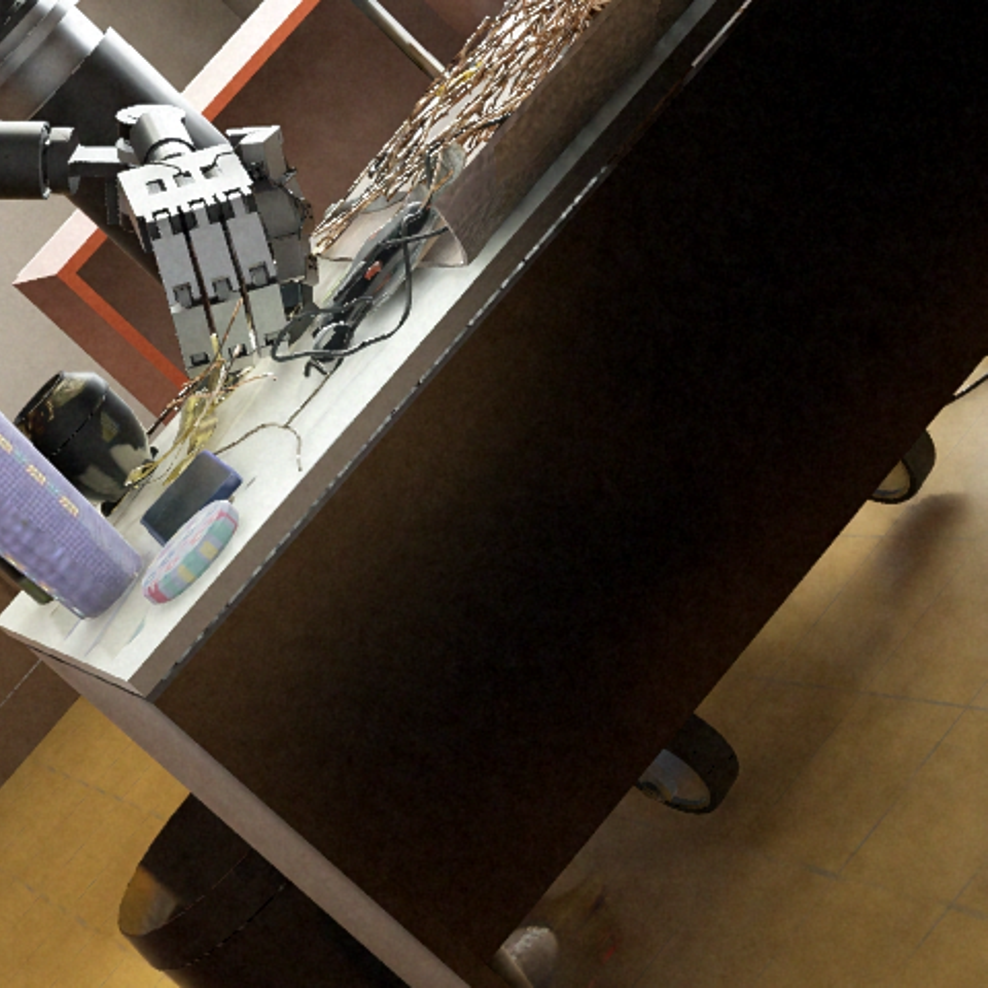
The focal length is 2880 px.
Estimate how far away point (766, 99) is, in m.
2.16
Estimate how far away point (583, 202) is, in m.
2.12
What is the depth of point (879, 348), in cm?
219.1
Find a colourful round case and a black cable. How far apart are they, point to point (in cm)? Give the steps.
Colourful round case: pixel (208, 523), depth ≈ 210.3 cm
Black cable: pixel (332, 342), depth ≈ 224.6 cm
Gap across the image ≈ 16.7 cm
Depth gap = 224.6 - 210.3 = 14.3 cm
Total distance = sqrt(gap across the image^2 + depth gap^2) = sqrt(16.7^2 + 14.3^2) = 22.0 cm
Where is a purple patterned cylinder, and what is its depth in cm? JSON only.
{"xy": [21, 517], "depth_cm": 221.7}
